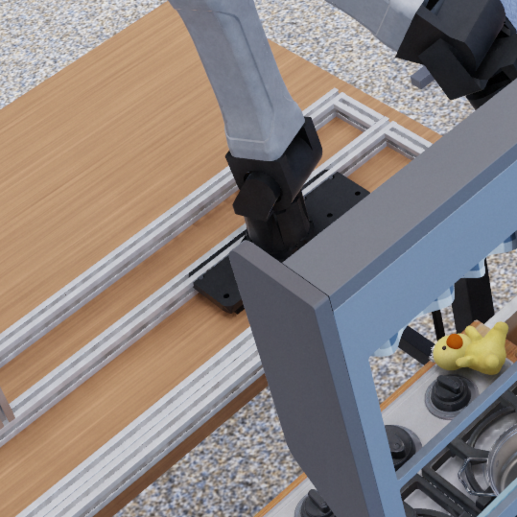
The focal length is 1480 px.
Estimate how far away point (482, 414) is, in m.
1.29
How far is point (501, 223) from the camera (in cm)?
82.7
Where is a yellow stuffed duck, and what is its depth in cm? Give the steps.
Pixel: (484, 357)
Endpoints: (435, 343), (504, 348)
Span in the image = sqrt((504 - 435)^2 + (348 - 343)^2) = 69 px
True span ≈ 6.2 cm
Depth = focal length * true span / span in the image = 1480 * 6.2 / 69 = 133.0 cm
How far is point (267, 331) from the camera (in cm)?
80.7
